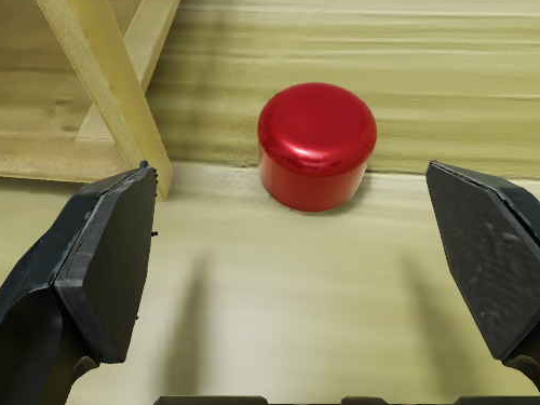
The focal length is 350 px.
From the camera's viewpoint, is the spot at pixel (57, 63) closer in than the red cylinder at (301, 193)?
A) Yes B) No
B
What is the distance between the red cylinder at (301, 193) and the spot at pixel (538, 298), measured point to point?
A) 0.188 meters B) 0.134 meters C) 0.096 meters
C
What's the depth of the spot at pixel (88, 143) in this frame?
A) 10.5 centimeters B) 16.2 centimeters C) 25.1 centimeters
B
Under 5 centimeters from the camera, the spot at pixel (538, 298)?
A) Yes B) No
B
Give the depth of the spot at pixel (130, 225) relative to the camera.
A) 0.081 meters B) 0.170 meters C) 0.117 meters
A
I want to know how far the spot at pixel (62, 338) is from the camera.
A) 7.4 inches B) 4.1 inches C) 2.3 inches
C
